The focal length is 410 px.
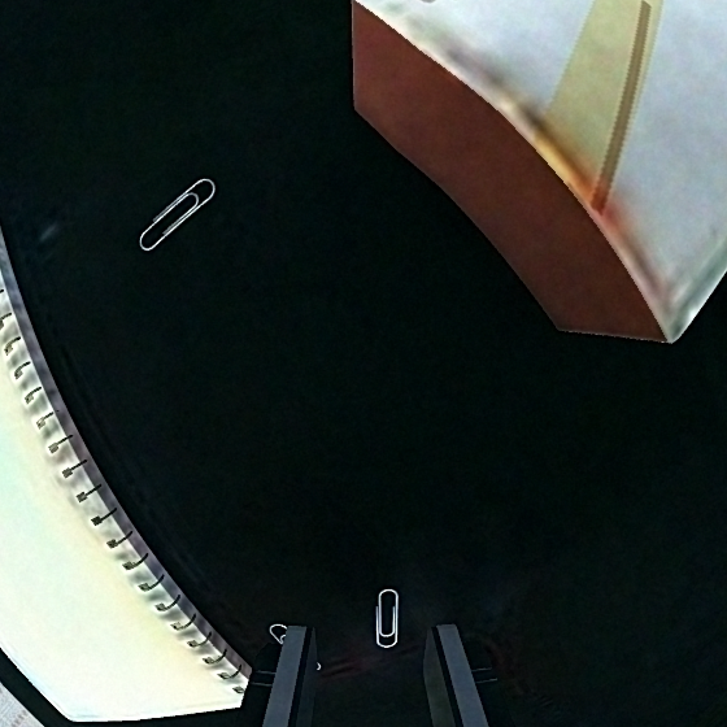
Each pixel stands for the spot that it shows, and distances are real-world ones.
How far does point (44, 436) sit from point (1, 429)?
24 millimetres

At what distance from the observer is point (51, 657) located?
0.116m

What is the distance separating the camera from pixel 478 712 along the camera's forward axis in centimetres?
6.0

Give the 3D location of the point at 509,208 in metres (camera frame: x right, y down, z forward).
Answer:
(0.032, -0.034, 0.081)

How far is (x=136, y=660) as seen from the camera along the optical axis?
0.374 ft

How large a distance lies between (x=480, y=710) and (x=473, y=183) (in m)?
0.115

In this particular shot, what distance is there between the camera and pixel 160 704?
0.118 metres

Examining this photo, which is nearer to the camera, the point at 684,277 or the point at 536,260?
the point at 684,277

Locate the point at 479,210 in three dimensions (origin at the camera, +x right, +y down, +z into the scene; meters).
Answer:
(0.029, -0.038, 0.095)

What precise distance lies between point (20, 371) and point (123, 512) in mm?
59

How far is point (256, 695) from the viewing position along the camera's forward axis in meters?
0.068

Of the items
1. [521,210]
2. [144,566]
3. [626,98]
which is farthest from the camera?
[144,566]

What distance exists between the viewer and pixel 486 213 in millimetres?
93

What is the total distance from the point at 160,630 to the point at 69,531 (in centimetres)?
4.8

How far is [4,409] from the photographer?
0.102 meters

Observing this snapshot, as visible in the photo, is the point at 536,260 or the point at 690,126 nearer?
the point at 690,126

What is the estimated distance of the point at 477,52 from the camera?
0.054 metres

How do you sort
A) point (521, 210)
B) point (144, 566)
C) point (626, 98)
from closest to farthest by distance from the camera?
1. point (626, 98)
2. point (521, 210)
3. point (144, 566)

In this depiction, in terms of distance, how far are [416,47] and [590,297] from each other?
6.1 cm

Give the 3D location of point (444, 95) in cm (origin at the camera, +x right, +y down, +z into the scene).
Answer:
(1.5, -4.9, 6.3)

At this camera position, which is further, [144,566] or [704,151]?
[144,566]

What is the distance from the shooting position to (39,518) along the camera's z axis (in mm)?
107

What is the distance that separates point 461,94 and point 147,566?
151 mm
